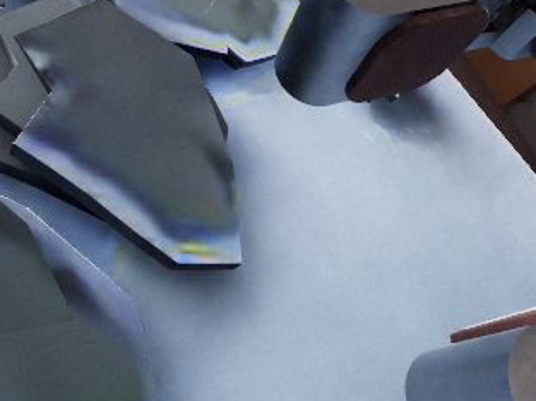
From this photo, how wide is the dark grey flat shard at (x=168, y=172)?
7.1 cm.
